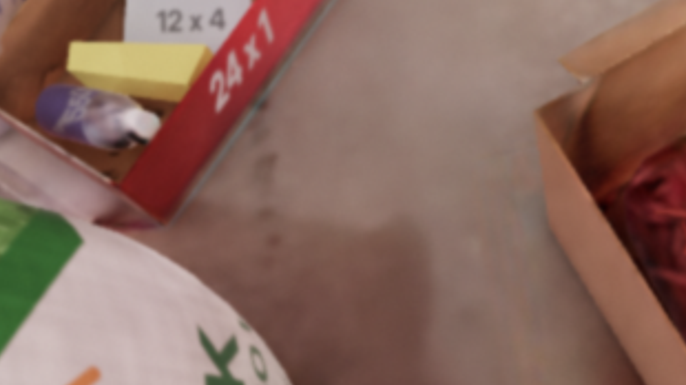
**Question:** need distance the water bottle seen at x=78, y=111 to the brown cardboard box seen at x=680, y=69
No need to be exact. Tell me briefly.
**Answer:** About 55 centimetres.

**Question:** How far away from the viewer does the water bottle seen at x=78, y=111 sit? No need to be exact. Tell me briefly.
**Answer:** About 94 centimetres.

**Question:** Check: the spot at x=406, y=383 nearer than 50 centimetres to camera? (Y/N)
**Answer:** N.

